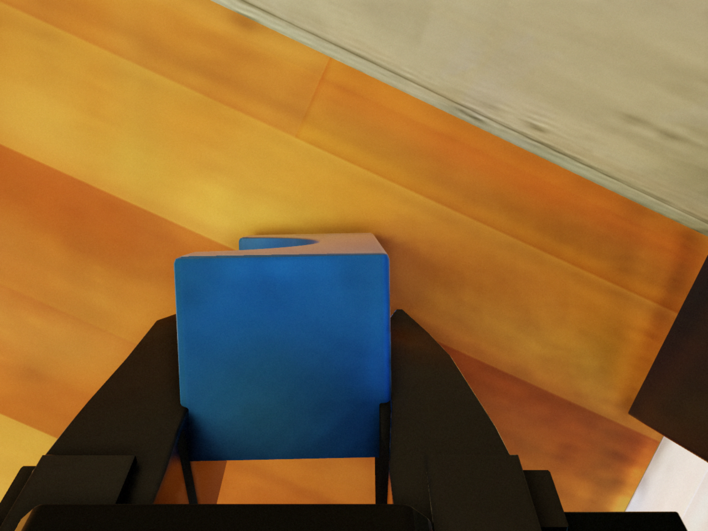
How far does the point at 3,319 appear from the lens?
147mm

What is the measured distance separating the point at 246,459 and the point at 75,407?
0.082m

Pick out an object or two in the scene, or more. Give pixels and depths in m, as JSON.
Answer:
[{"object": "blue arch", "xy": [248, 389], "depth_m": 0.085}]

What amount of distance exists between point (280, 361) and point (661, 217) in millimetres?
104

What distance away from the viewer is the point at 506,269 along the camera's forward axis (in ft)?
0.478

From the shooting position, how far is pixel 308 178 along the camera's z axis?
14.4cm

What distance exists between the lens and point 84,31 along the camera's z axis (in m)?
0.141

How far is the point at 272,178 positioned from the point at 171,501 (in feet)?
0.271

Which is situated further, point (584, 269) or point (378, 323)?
point (584, 269)

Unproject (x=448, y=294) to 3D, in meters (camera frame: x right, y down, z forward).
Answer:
(0.022, 0.007, 0.146)

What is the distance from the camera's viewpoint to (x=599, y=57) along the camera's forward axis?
75 millimetres

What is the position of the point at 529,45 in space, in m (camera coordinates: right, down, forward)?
(0.023, -0.029, 0.081)

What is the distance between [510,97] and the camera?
0.108 metres

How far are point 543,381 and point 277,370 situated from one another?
0.280ft

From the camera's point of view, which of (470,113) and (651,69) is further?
(470,113)

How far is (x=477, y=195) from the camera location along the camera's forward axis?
0.473ft

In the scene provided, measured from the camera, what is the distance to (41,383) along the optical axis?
0.488 feet

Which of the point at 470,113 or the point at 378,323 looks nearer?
the point at 378,323
